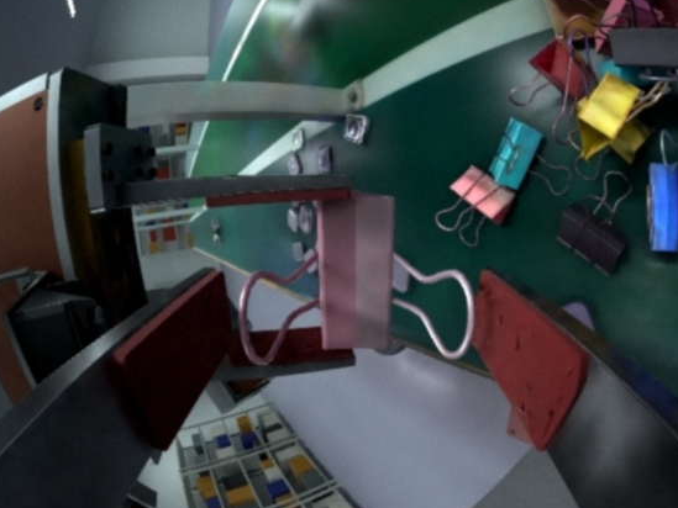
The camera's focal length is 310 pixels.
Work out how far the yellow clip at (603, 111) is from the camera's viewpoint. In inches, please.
The yellow clip at (603, 111) is at a depth of 4.2 inches.
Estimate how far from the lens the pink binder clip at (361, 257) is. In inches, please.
Relative to the camera, the pink binder clip at (361, 257) sits at a depth of 3.8 inches.
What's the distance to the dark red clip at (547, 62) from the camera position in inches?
The dark red clip at (547, 62) has a depth from the camera of 5.7 inches.
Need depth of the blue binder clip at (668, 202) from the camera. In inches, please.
The distance between the camera and the blue binder clip at (668, 202) comes out to 4.1 inches.
